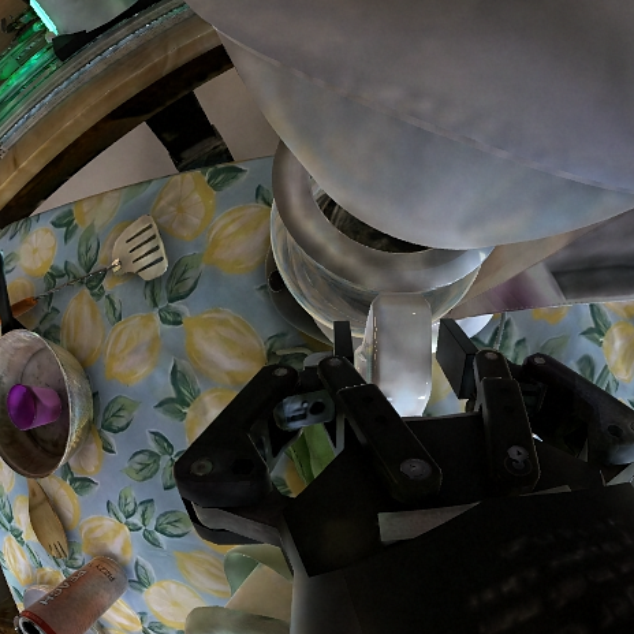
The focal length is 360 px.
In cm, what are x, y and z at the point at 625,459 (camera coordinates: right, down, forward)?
(8.8, 4.2, 7.1)

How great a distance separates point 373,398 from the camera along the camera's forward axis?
97 millimetres

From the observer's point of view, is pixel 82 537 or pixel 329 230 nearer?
pixel 329 230

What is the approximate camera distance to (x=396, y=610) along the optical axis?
3.4 cm

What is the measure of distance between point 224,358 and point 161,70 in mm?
351

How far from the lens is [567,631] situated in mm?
20

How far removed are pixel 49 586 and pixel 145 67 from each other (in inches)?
27.13

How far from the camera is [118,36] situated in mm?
293

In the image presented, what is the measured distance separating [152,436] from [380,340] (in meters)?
0.294

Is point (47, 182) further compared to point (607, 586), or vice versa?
point (47, 182)

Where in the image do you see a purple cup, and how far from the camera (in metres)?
(37, 401), 0.295 metres

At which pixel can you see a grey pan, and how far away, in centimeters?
[38, 357], 34.8 centimeters

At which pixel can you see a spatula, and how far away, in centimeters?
[122,268], 34.7 centimeters

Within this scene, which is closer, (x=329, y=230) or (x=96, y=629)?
(x=329, y=230)

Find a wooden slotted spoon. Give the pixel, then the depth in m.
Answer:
[44,532], 0.312 m

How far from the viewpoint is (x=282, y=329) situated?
33.9 centimetres

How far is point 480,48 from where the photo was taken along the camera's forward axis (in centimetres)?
3.5

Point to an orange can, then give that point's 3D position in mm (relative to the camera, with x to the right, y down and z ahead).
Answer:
[55,615], at (-238, 275, 188)

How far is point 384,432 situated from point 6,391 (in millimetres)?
471

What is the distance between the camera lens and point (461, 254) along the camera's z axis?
15.0 cm

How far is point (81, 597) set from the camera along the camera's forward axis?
8.99 inches

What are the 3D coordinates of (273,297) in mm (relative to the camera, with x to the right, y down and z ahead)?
(-39, -18, 328)
